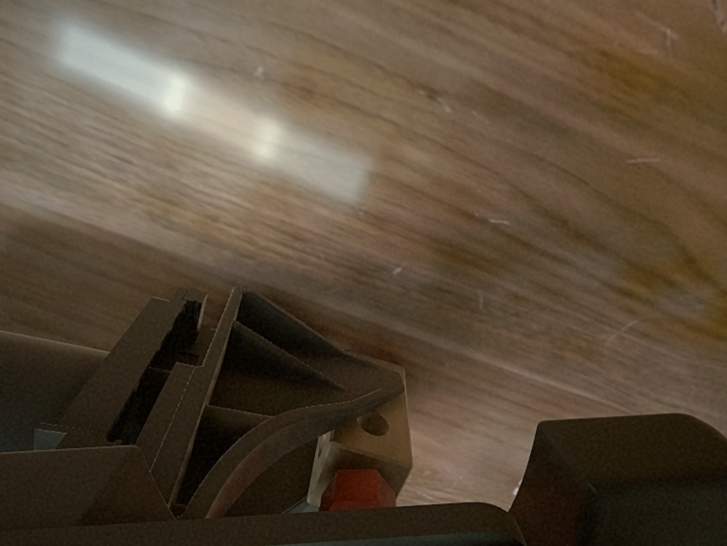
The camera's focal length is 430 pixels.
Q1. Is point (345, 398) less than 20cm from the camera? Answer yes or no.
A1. yes

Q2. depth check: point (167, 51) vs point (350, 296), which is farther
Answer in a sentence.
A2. Between point (350, 296) and point (167, 51), the one that lies farther from the camera is point (350, 296).

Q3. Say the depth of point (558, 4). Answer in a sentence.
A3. From the lens, point (558, 4) is about 14.9cm away.

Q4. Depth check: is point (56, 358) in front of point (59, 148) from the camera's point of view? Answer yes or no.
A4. yes

